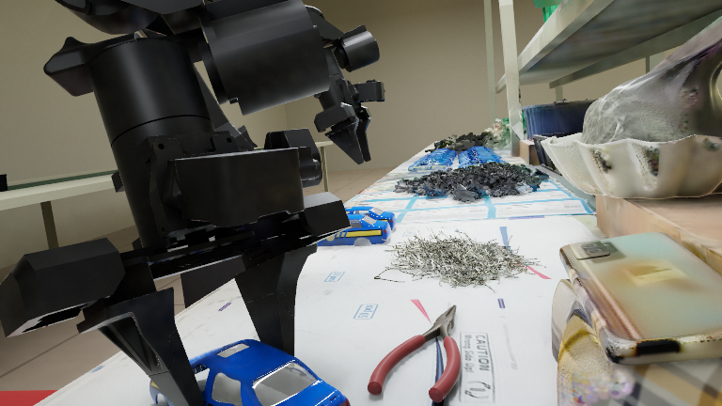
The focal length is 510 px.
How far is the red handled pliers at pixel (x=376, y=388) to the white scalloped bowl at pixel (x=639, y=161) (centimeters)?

36

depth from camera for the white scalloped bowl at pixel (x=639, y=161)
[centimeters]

49

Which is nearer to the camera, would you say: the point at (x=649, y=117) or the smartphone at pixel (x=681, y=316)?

smartphone at pixel (x=681, y=316)

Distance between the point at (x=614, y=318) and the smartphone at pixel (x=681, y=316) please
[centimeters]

3

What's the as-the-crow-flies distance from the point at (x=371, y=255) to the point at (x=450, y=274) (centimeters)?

15

